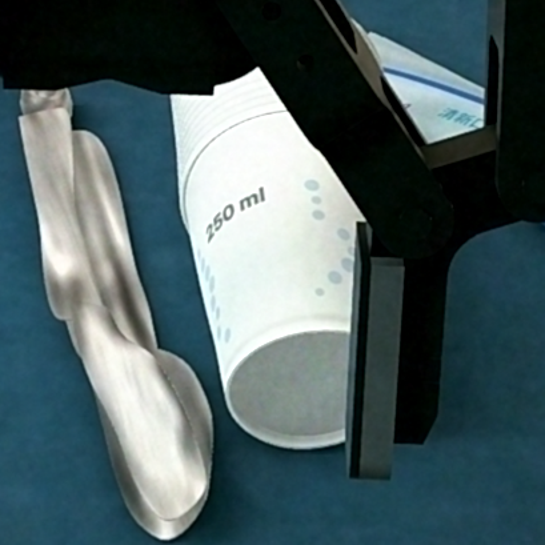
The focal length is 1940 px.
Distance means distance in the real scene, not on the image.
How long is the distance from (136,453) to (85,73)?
0.932 ft

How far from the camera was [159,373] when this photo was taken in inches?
22.87

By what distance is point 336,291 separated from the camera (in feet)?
1.84

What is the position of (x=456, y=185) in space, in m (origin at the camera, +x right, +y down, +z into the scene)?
(0.028, -0.013, 0.293)

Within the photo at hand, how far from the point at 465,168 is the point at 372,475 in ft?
0.17

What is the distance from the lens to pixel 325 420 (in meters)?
0.58

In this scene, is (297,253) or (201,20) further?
(297,253)

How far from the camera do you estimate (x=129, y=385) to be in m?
0.58

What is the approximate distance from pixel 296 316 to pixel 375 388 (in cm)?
25.4

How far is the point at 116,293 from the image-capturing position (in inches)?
25.02

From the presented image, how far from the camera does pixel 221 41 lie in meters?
0.28

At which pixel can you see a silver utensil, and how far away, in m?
[147, 380], 0.578 m

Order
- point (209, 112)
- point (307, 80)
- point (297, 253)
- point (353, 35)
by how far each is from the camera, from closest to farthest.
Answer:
point (307, 80)
point (353, 35)
point (297, 253)
point (209, 112)

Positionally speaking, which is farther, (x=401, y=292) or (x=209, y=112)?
(x=209, y=112)

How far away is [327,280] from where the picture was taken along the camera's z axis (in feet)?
1.84

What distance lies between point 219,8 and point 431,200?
4.3 cm

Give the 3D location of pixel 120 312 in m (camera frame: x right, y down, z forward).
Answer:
(-0.049, 0.013, 0.629)

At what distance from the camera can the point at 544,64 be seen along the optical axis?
11.10 inches
